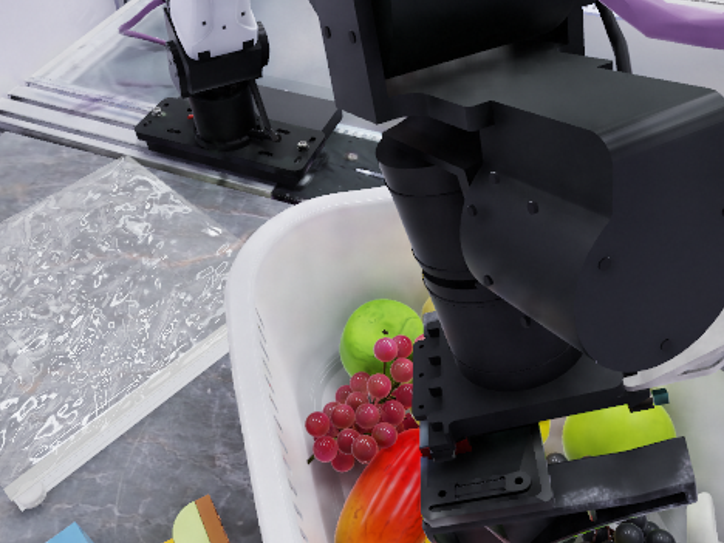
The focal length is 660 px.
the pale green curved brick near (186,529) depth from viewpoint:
405 millimetres
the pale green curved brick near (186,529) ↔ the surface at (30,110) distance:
582 millimetres
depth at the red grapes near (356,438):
414 millimetres
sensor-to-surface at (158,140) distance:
689 millimetres
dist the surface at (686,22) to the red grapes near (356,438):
333 millimetres
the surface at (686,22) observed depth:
125 millimetres
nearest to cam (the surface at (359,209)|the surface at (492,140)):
the surface at (492,140)
